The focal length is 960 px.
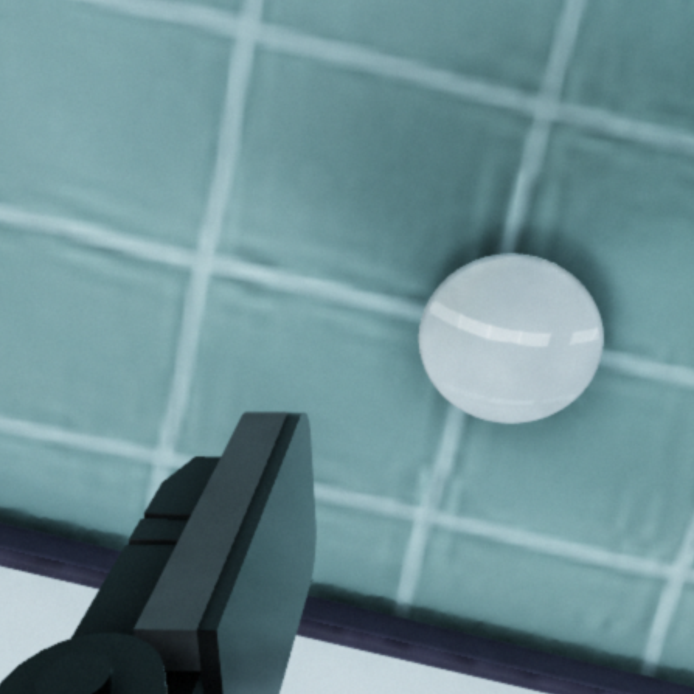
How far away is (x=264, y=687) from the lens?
10.0 centimetres

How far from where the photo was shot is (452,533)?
7.11 inches

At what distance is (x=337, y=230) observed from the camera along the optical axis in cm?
15.8

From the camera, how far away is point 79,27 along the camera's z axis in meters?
0.15

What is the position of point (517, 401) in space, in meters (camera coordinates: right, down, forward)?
(0.028, 0.008, 0.155)

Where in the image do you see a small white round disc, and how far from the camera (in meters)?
(508, 308), 0.148 meters

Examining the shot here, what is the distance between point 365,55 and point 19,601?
0.379 ft

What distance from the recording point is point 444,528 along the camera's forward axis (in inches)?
7.10

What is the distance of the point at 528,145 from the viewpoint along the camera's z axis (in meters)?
0.15

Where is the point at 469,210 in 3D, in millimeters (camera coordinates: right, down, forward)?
(20, -22, 153)

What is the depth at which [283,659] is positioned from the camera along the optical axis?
4.25 inches

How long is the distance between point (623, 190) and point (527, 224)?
0.02 metres

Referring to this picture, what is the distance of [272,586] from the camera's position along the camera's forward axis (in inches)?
4.01
